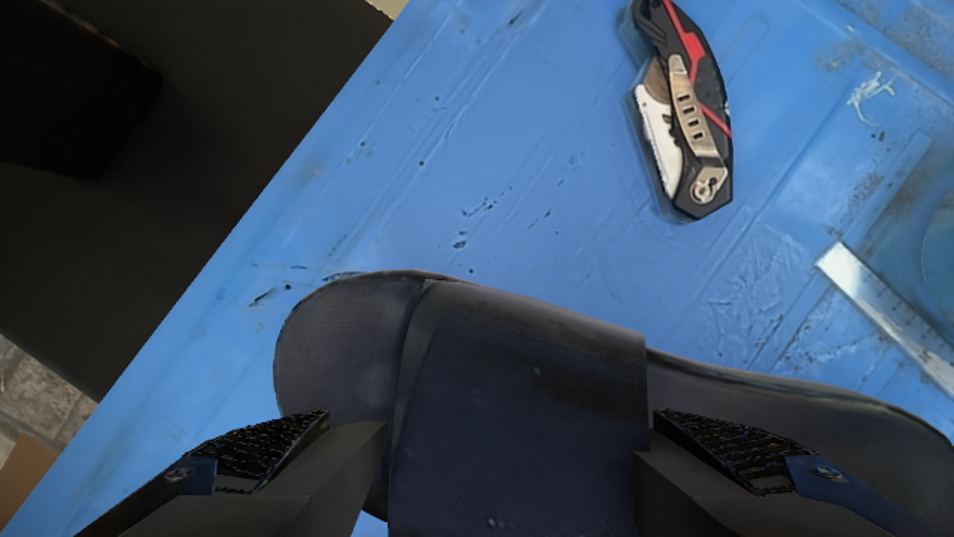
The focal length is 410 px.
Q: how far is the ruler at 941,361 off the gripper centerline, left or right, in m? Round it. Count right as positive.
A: 0.24
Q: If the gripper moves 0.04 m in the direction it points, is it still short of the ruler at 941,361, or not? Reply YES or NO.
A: YES
